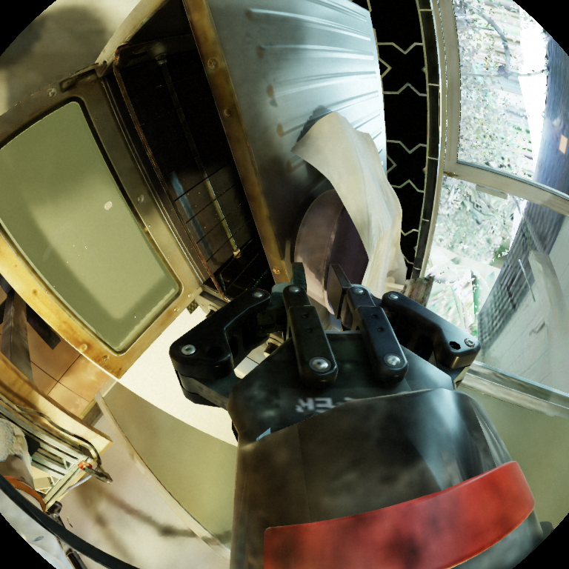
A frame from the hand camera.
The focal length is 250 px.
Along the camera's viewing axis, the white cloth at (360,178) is 5.9 inches out.
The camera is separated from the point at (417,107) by 13.9 inches.
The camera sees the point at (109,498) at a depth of 27.0 inches.
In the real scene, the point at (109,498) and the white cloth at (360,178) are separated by 60.4 inches, point to point.
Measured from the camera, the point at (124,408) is 41.3 inches away.
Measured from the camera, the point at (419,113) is 14.1 inches away.
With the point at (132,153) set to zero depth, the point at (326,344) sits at -5.3 inches.
